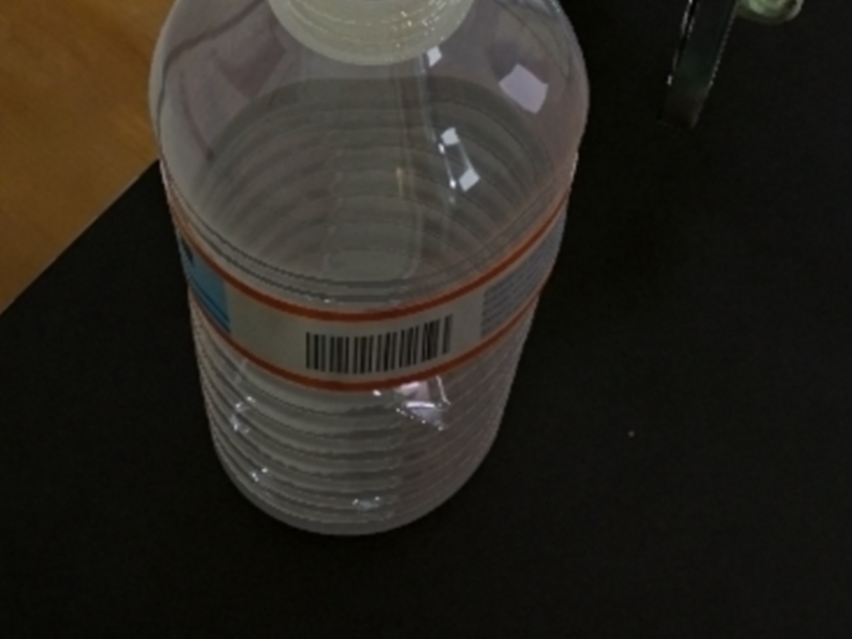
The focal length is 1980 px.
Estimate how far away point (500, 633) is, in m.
0.41
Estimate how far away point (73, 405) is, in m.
0.43
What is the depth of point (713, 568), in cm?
42.3
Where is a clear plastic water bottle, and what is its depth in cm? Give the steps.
Pixel: (400, 228)
Edges: (174, 228), (577, 150)
Size in pixels = sqrt((577 - 174)^2 + (228 - 150)^2) = 410 px
True size ≈ 6.3 cm
Distance = focal length * true size / size in pixels = 1980 * 6.3 / 410 = 30.4 cm
